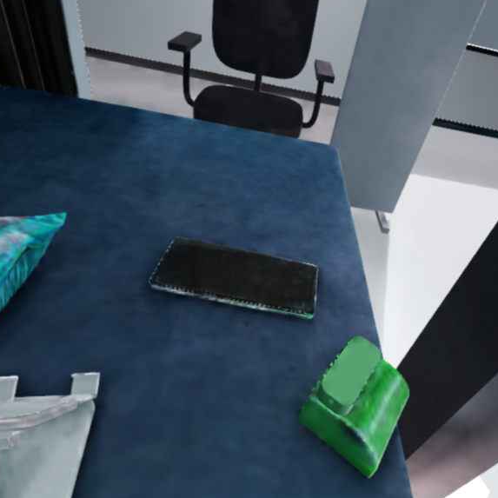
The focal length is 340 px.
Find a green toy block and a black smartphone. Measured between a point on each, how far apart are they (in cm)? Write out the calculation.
Green toy block: pixel (366, 407), depth ≈ 23.9 cm
Black smartphone: pixel (202, 270), depth ≈ 34.3 cm
Gap across the image ≈ 16.8 cm
Depth gap = 34.3 − 23.9 = 10.4 cm
Total distance = √(gap across the image² + depth gap²) = √(16.8² + 10.4²) = 19.8 cm
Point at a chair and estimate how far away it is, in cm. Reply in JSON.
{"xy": [253, 38], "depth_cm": 158.6}
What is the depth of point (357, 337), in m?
0.265
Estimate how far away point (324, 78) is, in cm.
137.1
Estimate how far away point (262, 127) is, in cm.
139.6
